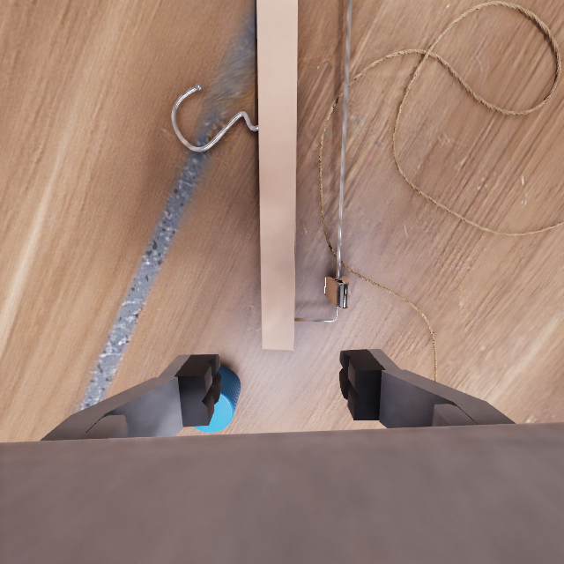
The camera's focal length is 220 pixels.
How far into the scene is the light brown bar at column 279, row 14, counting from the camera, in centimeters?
14.8
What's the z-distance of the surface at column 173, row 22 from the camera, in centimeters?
16.3
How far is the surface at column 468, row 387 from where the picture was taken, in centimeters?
21.9
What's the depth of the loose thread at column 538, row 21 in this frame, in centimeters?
16.3
